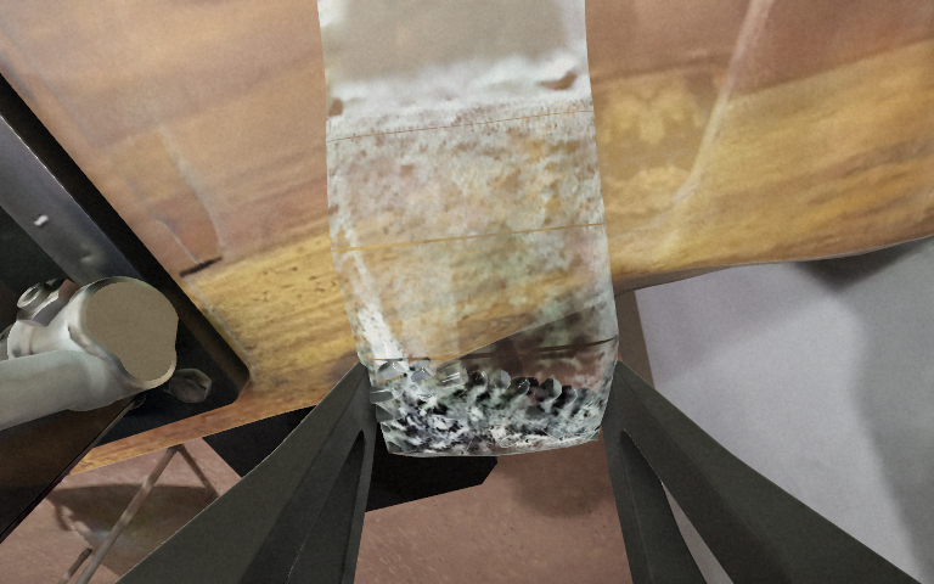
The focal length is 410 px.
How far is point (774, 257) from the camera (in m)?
0.146
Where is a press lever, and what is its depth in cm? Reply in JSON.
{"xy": [113, 336], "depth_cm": 11.1}
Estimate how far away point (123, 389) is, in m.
0.113
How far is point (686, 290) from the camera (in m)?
0.440
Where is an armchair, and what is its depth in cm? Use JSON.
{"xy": [142, 492], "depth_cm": 113.8}
